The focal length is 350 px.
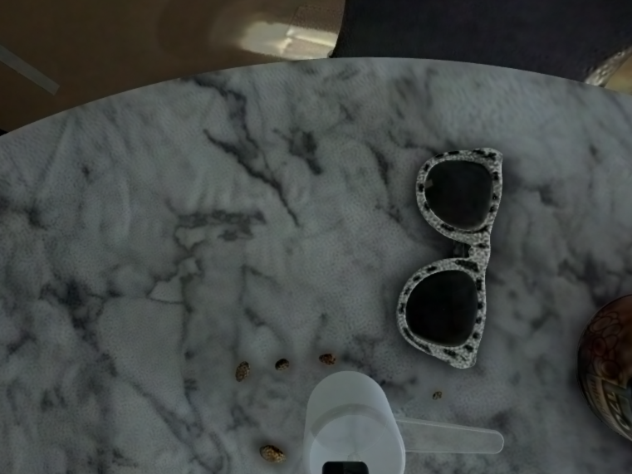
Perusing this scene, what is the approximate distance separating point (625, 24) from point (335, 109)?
0.456 m

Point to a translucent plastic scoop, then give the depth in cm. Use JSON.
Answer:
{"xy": [370, 429], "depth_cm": 14.7}

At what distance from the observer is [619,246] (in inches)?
7.69

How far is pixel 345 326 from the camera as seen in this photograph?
19.7cm

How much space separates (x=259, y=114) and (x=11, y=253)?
0.538 ft

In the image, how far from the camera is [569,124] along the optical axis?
0.202 m

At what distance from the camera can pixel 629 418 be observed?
159mm

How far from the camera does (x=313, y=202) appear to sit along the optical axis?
0.668 ft

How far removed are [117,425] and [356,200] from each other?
185 millimetres

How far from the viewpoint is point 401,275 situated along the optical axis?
0.199 meters

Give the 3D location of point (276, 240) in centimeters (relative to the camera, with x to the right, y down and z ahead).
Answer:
(-2.3, 0.2, 20.3)

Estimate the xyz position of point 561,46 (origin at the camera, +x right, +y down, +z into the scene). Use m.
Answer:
(0.327, -0.253, 0.455)

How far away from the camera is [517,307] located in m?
0.195

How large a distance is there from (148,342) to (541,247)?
0.232m

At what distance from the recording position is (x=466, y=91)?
206 millimetres

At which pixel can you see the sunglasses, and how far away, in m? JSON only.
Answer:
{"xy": [433, 326], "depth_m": 0.181}
